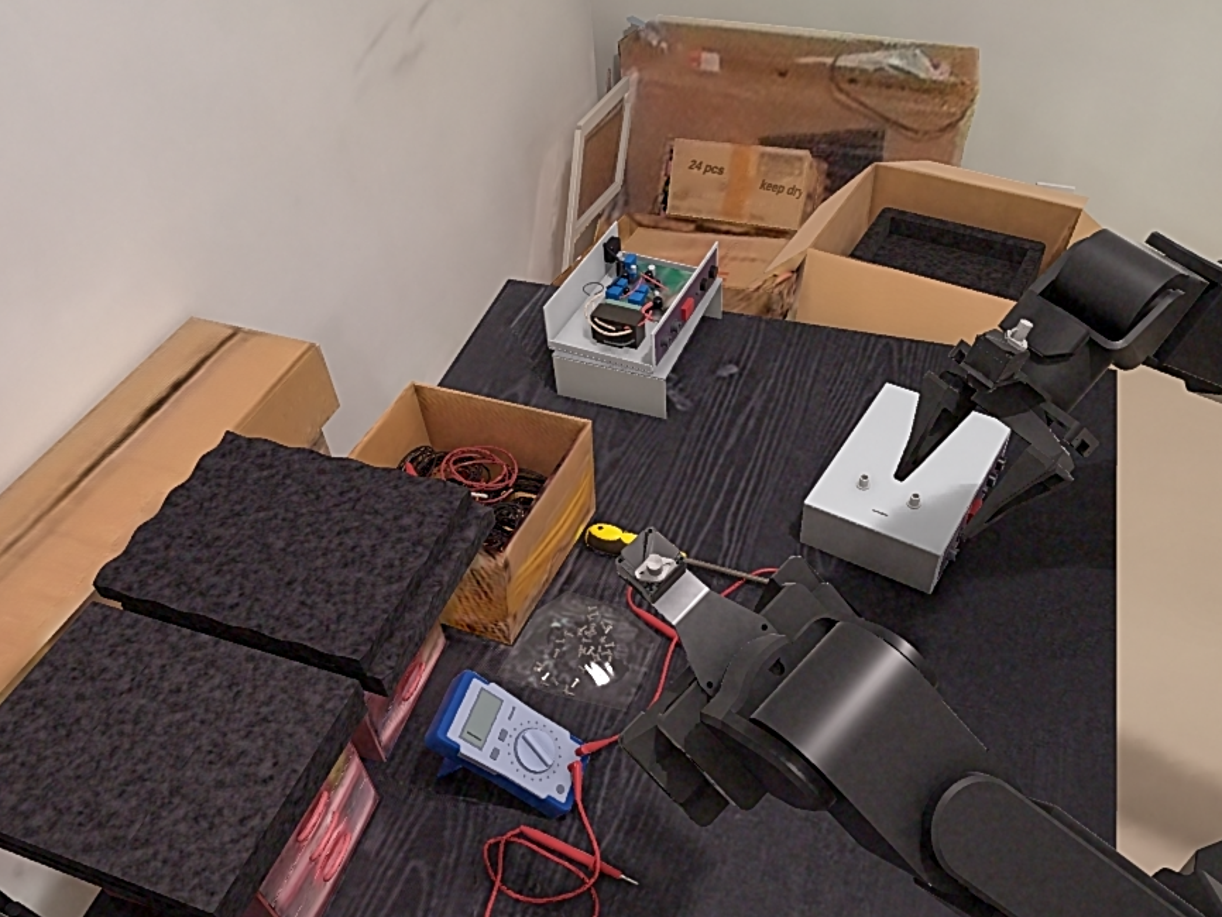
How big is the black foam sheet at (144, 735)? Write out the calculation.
Actual span ≈ 19.6 cm
Edge pixels: (91, 874), (186, 629)
Span in pixels = sqrt((186 - 91)^2 + (874 - 629)^2) = 263 px
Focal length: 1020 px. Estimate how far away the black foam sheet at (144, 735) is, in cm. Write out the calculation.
Distance from the camera = focal length * actual span / span in pixels = 1020 * 19.6 / 263 = 76.0 cm
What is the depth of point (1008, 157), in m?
2.335
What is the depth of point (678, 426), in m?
1.181
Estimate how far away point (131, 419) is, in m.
1.256
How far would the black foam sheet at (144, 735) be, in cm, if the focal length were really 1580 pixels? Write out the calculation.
Distance from the camera = focal length * actual span / span in pixels = 1580 * 19.6 / 263 = 117.7 cm
